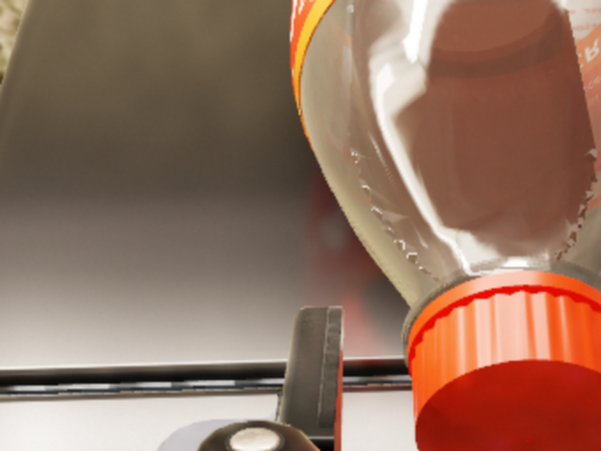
How far are point (112, 395) and the bottle seen at (506, 82) from each other?
Answer: 91 millimeters
Order the bottle seen at (506, 82) and point (278, 135) by distance to the camera: which is closest?
Answer: the bottle seen at (506, 82)
How much distance separates the camera from point (179, 216)?
Answer: 248 millimeters
What is the distance between the camera and point (53, 50)?
Answer: 292 millimeters
Depth to point (195, 101), please.
Answer: 276 millimeters
Please report the distance between the lens and point (48, 264).
Answer: 238 millimeters
